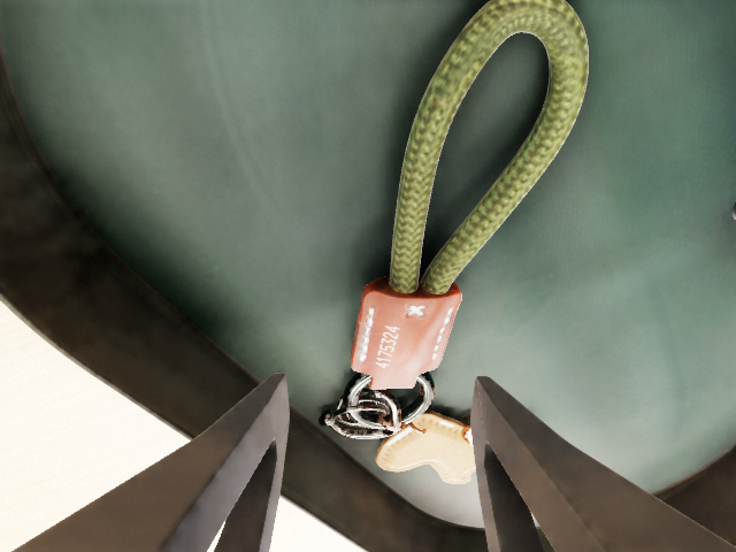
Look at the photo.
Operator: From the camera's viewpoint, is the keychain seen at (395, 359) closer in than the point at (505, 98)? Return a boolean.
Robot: False
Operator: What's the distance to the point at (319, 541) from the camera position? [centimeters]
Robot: 22.0 cm or so.
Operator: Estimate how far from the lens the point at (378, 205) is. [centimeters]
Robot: That's 11.6 cm.
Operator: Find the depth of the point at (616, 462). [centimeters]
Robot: Roughly 20.2 cm.
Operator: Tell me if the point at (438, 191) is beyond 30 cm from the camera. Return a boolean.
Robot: False
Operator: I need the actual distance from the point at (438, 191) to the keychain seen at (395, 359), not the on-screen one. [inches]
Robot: It's about 1.9 in.
